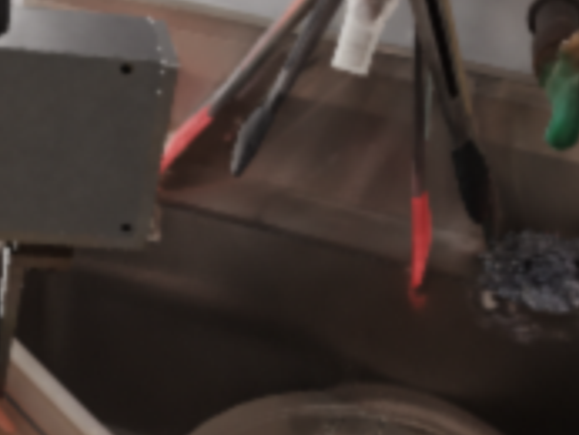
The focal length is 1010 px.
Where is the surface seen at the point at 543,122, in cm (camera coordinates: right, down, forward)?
(18.2, -7.0, 81.0)

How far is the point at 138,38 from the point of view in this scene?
0.381 meters

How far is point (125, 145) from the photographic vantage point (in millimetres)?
382

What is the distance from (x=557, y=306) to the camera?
764 millimetres

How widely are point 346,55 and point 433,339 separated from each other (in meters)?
0.316

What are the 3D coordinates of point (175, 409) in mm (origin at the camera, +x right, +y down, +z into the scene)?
(-100, 170, 892)

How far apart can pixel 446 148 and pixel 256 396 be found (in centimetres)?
25.5

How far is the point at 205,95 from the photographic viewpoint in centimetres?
83.3

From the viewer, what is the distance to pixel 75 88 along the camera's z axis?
1.195ft

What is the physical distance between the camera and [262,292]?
2.694 ft

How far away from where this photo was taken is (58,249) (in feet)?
1.322

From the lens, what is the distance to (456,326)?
2.661 ft

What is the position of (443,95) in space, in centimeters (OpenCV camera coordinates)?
(9.3, -7.7, 67.8)

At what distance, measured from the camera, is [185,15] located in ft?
2.666
